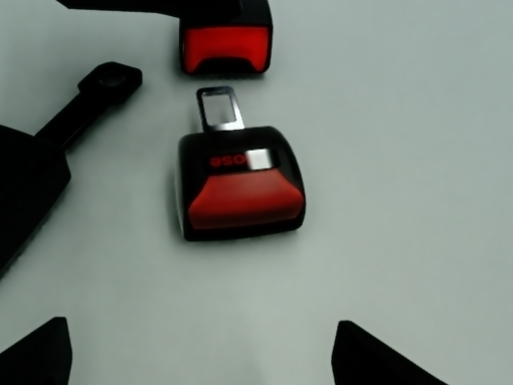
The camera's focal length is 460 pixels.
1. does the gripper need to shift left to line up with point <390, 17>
No
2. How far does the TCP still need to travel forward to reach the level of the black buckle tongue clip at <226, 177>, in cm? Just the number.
7.7
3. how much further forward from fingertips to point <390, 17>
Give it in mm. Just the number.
237
